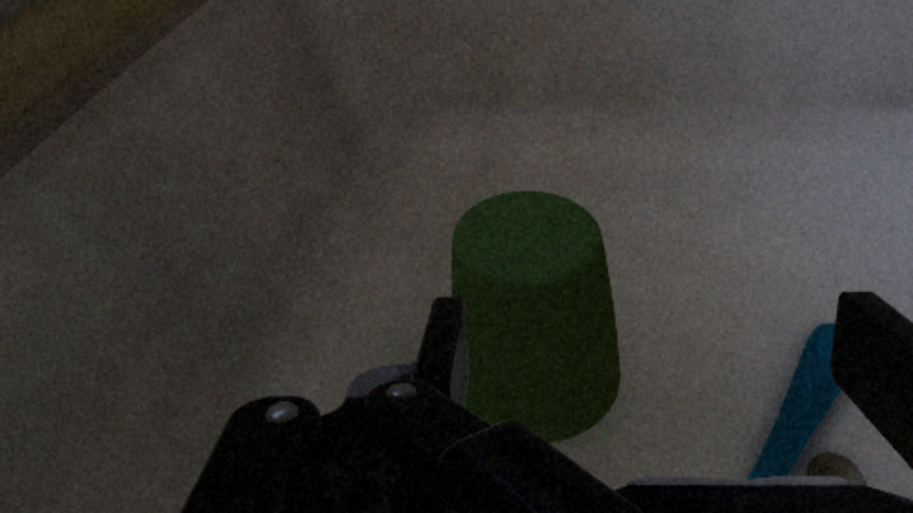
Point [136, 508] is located 20 centimeters from the end effector's fingertips.
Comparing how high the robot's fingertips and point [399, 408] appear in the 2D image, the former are higher.
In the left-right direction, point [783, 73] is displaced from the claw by 14 centimeters to the right.
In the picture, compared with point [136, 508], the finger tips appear higher.
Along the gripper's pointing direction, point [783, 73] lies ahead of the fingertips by 29 centimeters.
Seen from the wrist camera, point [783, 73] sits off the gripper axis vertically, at 3 centimeters up.
